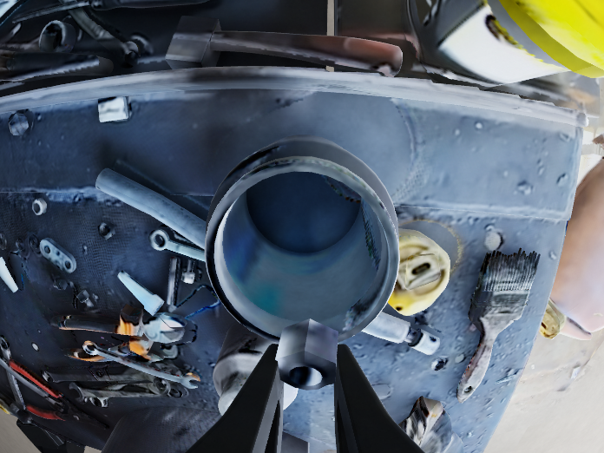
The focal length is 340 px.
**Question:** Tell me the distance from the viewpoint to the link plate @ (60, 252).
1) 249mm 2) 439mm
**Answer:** 1

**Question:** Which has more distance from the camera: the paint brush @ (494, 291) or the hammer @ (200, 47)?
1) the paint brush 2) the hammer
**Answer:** 1

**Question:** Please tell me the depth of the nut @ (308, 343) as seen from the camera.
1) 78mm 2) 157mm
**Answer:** 1

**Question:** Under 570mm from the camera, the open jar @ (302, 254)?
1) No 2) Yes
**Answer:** 2

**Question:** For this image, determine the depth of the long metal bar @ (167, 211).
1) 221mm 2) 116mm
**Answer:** 1

